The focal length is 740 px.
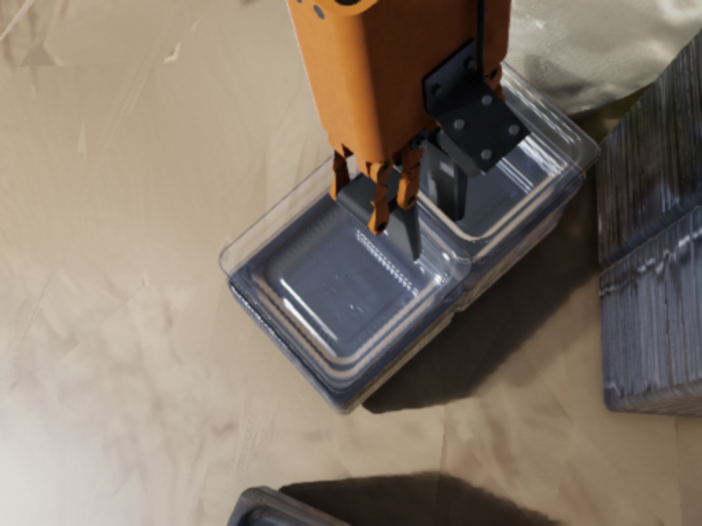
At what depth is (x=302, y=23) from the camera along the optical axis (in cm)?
25.5

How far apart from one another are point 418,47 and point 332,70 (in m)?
0.032

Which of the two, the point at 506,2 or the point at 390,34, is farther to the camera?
the point at 506,2

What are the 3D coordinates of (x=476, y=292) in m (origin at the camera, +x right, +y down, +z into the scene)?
(0.082, 0.019, 0.486)

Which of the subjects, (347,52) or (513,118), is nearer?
(347,52)

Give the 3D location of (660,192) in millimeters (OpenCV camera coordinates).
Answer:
(190, -43, 455)

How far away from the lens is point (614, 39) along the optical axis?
0.484 m

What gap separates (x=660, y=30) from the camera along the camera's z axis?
48.5 centimetres

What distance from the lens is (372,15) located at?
23.5cm

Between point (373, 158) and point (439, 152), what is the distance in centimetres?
8.7

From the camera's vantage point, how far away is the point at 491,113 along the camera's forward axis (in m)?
0.297

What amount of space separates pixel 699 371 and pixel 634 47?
0.226 meters

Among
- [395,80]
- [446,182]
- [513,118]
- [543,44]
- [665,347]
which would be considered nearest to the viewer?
[395,80]

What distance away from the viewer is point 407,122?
11.54 inches

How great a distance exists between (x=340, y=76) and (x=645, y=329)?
29.4cm

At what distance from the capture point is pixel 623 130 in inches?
20.69

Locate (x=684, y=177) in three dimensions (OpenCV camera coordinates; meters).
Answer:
(0.191, -0.049, 0.424)

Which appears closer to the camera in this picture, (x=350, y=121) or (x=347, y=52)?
(x=347, y=52)

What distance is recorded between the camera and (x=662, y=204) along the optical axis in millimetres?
450

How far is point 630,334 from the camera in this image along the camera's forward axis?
0.483m

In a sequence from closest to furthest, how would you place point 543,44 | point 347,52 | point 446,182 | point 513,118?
point 347,52 < point 513,118 < point 446,182 < point 543,44

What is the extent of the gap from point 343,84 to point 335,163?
7.9cm

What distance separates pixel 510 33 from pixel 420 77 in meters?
0.234
